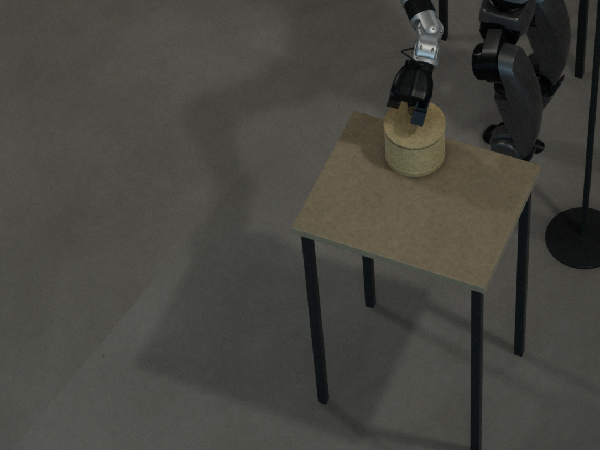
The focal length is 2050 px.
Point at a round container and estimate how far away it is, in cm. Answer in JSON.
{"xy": [433, 160], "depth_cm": 441.9}
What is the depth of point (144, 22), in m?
5.776
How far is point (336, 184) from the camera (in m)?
4.446
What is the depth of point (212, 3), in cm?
580.3
